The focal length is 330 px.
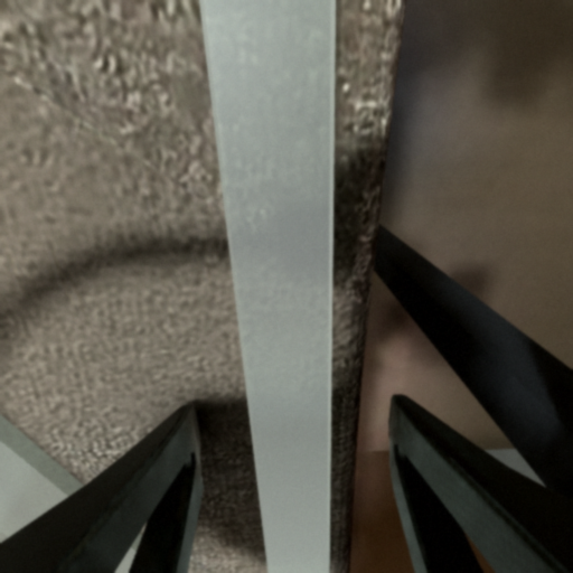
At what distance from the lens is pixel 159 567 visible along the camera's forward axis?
6.8cm

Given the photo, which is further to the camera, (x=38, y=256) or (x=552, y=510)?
(x=38, y=256)

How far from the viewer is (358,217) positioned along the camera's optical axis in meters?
0.072

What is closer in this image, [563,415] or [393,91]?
[393,91]

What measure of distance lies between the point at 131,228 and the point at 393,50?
6.4 cm

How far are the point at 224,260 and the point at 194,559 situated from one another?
0.118 metres

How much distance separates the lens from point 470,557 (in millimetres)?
67

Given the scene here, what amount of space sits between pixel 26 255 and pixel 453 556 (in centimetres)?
11.2

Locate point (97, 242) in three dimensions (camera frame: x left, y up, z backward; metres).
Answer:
(0.042, 0.010, -0.072)

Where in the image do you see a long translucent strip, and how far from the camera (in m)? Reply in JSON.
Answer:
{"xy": [263, 157], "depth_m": 0.061}

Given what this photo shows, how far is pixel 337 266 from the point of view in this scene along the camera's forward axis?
0.252 ft

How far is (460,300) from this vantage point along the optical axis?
12.05 inches

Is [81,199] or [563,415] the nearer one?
[81,199]

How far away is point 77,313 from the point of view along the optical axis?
7.9 cm

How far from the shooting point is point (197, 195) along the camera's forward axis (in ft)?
0.226

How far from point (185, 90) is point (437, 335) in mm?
303

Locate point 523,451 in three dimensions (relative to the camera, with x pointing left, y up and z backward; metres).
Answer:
(-0.145, -0.101, -0.201)

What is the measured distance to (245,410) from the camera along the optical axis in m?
0.093
